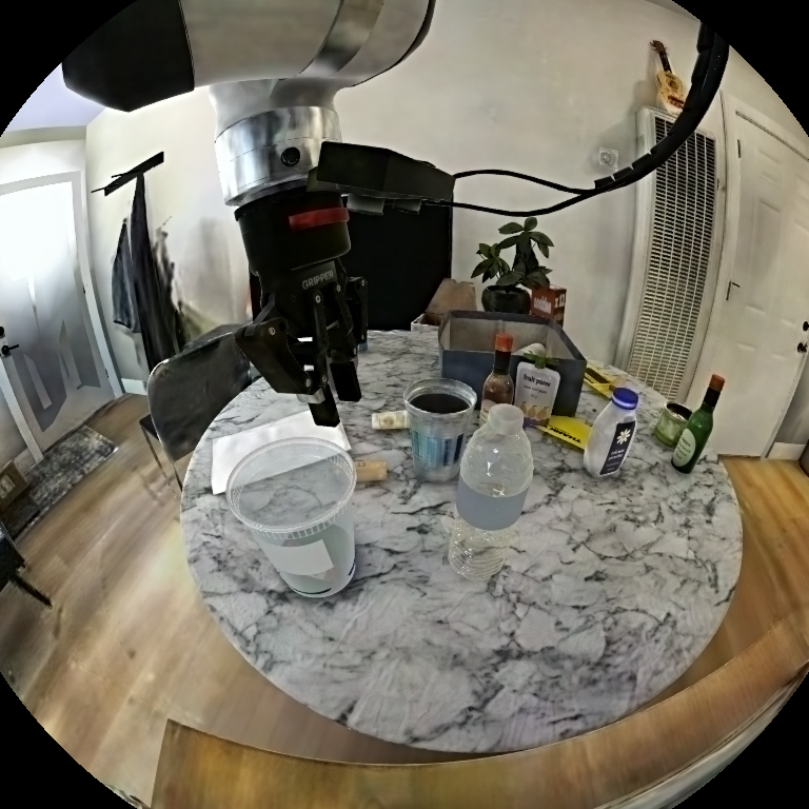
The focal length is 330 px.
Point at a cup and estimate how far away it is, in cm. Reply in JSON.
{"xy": [446, 415], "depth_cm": 38.3}
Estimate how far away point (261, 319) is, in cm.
18.6
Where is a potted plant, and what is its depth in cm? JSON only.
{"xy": [518, 303], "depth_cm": 105.9}
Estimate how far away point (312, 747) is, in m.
0.537
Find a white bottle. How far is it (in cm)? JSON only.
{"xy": [605, 450], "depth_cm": 41.4}
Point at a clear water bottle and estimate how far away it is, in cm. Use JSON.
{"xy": [485, 465], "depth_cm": 24.5}
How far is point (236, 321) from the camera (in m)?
1.796
